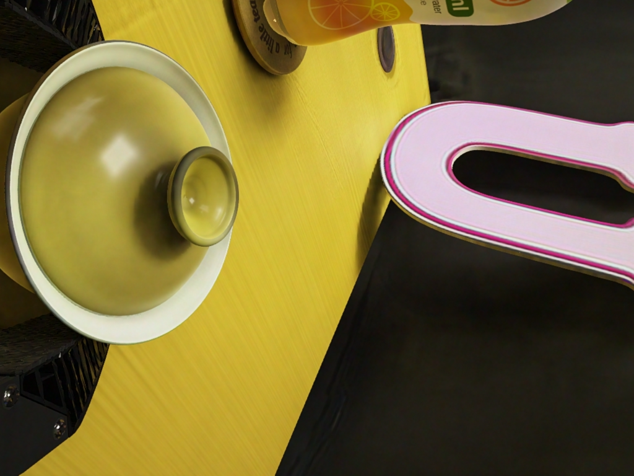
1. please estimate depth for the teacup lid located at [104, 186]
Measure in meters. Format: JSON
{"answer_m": 0.138}
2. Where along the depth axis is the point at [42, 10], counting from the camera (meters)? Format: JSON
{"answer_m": 0.127}
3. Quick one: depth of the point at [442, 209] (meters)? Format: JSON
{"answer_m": 0.465}
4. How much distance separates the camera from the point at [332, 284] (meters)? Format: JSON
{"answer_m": 0.442}
